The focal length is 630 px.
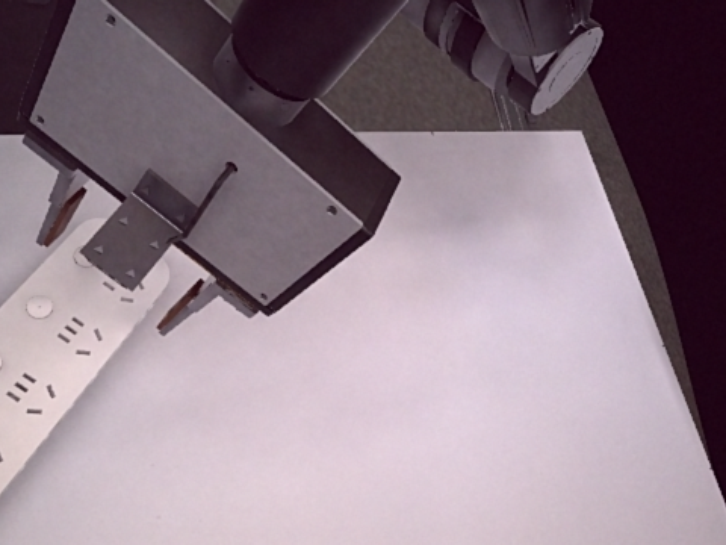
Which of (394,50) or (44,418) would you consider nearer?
(44,418)

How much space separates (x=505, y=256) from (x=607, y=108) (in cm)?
146.3

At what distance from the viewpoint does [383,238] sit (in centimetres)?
54.3

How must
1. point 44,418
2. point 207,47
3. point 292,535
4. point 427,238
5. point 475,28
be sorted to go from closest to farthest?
point 207,47, point 44,418, point 292,535, point 475,28, point 427,238

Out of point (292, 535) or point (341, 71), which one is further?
point (292, 535)

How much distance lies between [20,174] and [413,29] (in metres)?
1.366

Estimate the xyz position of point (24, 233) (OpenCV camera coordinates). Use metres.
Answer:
(-0.223, -0.025, 0.408)

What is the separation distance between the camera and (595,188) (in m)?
0.699

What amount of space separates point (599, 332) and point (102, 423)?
0.464 m

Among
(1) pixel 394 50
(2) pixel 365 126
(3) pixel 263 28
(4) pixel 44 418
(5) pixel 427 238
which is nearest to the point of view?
(3) pixel 263 28

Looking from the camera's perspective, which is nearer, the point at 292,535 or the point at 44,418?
the point at 44,418

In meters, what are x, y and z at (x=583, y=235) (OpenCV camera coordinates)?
(0.229, -0.039, 0.664)

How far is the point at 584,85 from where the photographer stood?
1.876m

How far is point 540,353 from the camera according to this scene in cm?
58.4

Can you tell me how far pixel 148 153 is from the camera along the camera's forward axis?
0.254 metres

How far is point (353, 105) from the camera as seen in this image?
4.711 feet

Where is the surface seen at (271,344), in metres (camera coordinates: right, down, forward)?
(-0.068, 0.053, 0.464)

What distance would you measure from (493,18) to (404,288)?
0.253 metres

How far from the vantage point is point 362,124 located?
1.429 m

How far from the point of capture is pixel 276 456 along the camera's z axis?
0.438 meters

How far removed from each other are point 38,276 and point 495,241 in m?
0.397

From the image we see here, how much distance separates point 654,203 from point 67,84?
5.886 ft

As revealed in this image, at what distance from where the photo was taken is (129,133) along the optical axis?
0.251 metres
